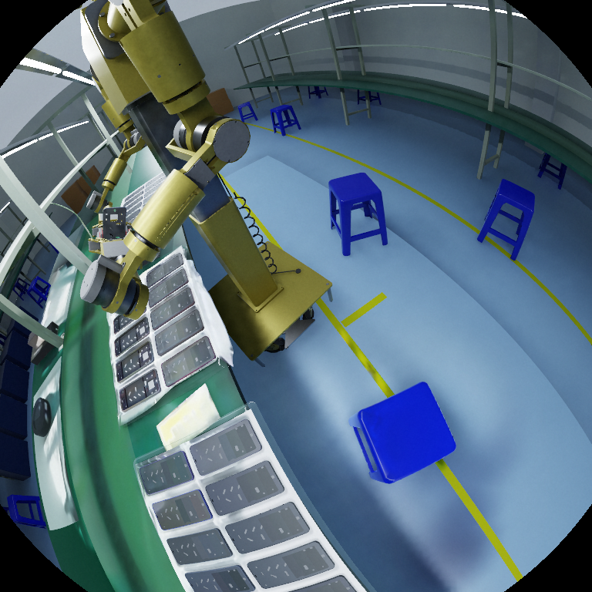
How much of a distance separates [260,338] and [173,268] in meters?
0.47

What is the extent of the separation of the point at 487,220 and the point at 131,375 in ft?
6.45

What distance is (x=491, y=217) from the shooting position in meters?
1.19

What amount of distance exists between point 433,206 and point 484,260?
2.006 feet

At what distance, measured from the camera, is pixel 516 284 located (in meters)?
1.14

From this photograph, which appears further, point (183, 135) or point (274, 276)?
point (274, 276)

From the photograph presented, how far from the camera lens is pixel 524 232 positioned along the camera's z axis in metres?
1.05

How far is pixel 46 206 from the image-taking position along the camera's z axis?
56.8cm

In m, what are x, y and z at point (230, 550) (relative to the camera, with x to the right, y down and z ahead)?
(-0.133, 0.515, 0.301)

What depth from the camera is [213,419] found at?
489 mm

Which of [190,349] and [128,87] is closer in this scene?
[128,87]

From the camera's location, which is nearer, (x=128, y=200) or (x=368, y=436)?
(x=368, y=436)

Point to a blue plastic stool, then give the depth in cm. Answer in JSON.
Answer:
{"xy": [403, 443], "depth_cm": 60.5}

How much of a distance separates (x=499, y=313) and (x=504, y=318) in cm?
4.3

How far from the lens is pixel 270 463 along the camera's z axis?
15.94 inches

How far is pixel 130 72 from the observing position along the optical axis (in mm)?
286

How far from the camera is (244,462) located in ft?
1.35

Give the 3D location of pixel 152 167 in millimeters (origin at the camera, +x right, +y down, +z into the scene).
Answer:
(-1282, -1145, 1763)
